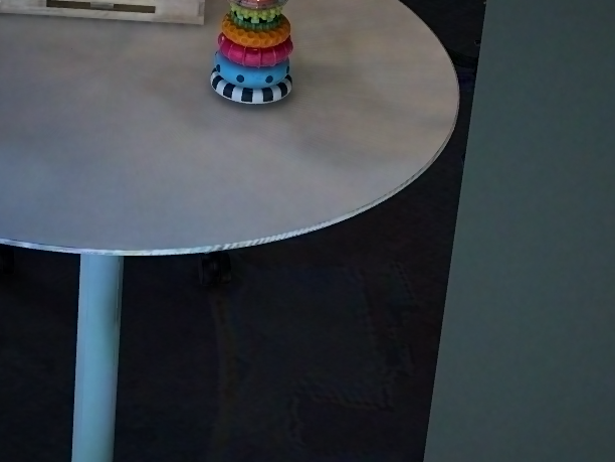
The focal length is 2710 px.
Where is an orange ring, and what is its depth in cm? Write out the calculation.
Pixel: (262, 37)
Endpoints: (222, 28), (290, 32)
Span in pixels = sqrt((290 - 222)**2 + (32 - 28)**2) = 68 px
Actual span ~ 8.7 cm
Distance from the camera = focal length * actual span / span in pixels = 2710 * 8.7 / 68 = 346.7 cm
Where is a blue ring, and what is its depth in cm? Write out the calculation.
Pixel: (230, 72)
Endpoints: (215, 65), (287, 74)
Span in pixels = sqrt((287 - 215)**2 + (74 - 65)**2) = 73 px
Actual span ~ 9.4 cm
Distance from the camera = focal length * actual span / span in pixels = 2710 * 9.4 / 73 = 349.0 cm
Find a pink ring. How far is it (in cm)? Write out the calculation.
Pixel: (251, 57)
Endpoints: (220, 49), (291, 52)
Span in pixels = sqrt((291 - 220)**2 + (52 - 49)**2) = 71 px
Actual span ~ 9.1 cm
Distance from the camera = focal length * actual span / span in pixels = 2710 * 9.1 / 71 = 347.3 cm
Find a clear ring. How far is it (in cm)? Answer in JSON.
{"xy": [249, 4], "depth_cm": 343.1}
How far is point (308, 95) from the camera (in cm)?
354.0
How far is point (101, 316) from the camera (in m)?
3.733
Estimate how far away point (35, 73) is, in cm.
352.3
